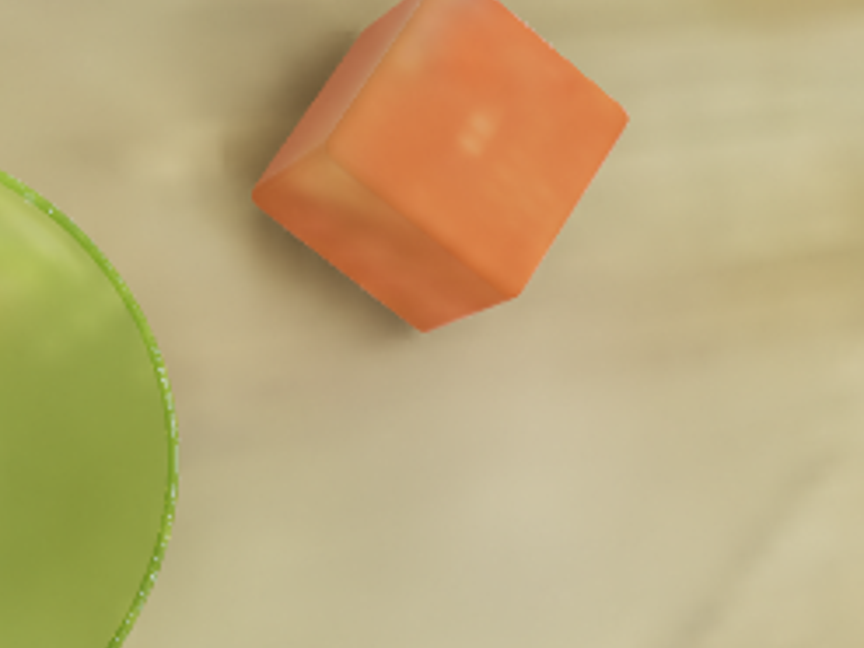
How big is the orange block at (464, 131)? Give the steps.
True size ≈ 6.9 cm
Endpoints: (350, 279), (539, 35)
Size in the image = √((539 - 350)² + (279 - 35)²) = 309 px
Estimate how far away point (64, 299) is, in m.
0.422
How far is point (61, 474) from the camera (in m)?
0.442
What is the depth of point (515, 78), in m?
0.457
